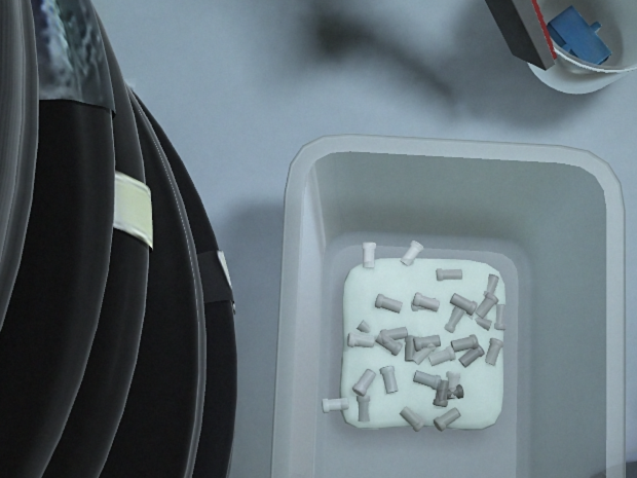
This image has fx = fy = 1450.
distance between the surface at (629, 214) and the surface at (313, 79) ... 14.1 cm
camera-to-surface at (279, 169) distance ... 59.4 cm
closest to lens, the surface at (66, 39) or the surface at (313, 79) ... the surface at (66, 39)
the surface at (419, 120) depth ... 60.2 cm
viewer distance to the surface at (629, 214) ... 60.1 cm
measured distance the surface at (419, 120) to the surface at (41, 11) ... 29.4 cm
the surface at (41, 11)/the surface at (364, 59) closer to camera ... the surface at (41, 11)
